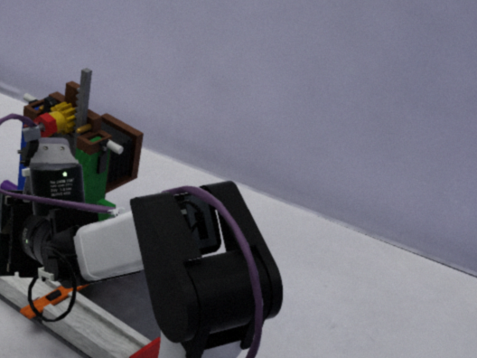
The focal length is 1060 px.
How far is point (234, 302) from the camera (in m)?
0.848
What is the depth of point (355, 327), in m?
1.491
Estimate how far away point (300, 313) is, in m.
1.498
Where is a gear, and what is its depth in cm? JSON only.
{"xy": [66, 117], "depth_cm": 139.2}
